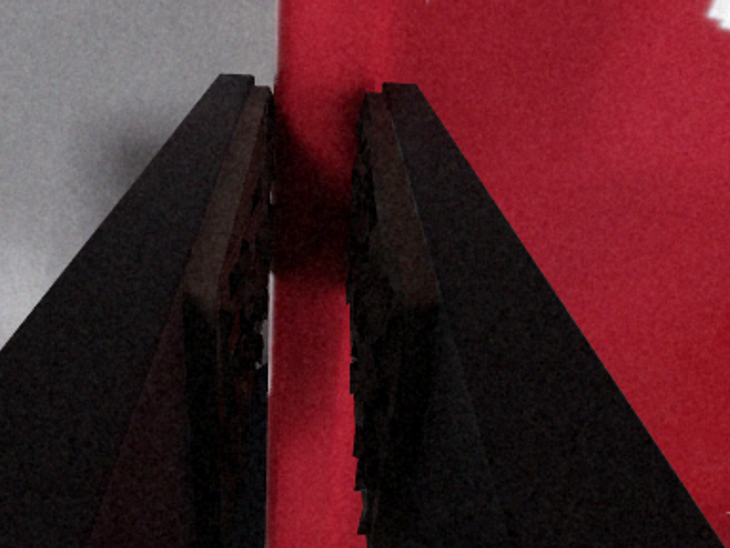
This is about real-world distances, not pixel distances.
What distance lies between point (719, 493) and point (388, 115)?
0.181 meters

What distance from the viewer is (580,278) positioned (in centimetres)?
13.1

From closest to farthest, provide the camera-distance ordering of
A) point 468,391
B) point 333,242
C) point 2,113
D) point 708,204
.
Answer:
point 468,391, point 333,242, point 708,204, point 2,113

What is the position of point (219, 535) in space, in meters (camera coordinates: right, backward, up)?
(-0.010, -0.047, -0.019)

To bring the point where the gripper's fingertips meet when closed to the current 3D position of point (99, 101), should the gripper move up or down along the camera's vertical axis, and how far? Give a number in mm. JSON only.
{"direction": "up", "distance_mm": 32}

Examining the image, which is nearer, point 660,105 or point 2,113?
point 660,105

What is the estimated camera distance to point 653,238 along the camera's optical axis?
0.132m

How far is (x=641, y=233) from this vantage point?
5.13 inches

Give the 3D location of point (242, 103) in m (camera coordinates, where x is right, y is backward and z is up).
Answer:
(-0.012, -0.066, 0.017)

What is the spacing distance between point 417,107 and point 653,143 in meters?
0.068

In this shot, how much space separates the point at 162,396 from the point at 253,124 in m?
0.036

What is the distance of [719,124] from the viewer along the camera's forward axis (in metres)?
0.123

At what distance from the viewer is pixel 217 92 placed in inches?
2.71

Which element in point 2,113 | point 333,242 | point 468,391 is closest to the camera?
point 468,391

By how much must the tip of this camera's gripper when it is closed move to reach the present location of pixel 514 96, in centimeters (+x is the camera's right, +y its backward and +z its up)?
(2.9, -2.2, 1.6)

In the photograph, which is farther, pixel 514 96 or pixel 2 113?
pixel 2 113

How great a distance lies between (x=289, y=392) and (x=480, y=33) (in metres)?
0.058

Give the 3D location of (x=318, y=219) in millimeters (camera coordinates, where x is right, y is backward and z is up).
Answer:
(-6, -81, 7)

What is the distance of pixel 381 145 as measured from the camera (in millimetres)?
61

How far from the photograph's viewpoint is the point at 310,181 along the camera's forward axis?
0.255ft

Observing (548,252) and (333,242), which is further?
(548,252)

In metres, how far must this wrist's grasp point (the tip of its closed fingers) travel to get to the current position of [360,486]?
0.041

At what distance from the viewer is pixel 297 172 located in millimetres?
77

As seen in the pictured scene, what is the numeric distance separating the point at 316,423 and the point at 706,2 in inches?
3.53

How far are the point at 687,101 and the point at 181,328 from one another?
10.8 centimetres

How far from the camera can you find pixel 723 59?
0.380 feet

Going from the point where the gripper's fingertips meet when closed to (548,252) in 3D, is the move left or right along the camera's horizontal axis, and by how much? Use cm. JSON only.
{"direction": "right", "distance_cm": 4.0}
